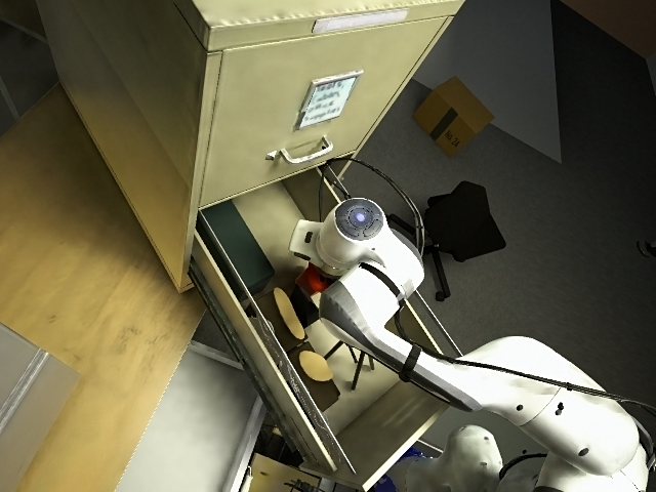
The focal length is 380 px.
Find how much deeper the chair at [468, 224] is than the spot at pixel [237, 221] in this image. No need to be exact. 105 cm
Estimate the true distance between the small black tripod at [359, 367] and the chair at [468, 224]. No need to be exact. 130 cm
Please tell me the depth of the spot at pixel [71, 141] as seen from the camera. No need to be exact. 103 cm
